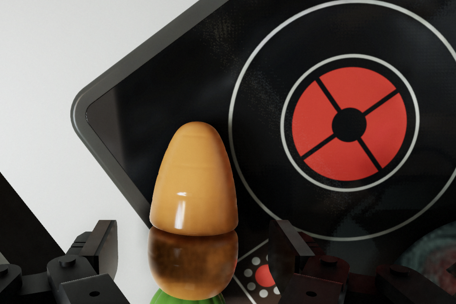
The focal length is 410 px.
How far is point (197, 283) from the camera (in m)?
0.15
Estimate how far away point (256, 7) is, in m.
0.18
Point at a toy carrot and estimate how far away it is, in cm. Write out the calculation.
Location: (196, 186)
Endpoints: (193, 121), (193, 235)
Size in the image = 235 − 121 = 114 px
Physical size ≈ 4.4 cm
Distance from the camera = focal length × physical size ÷ size in the image = 410 × 4.4 ÷ 114 = 15.8 cm
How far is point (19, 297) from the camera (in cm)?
11.6
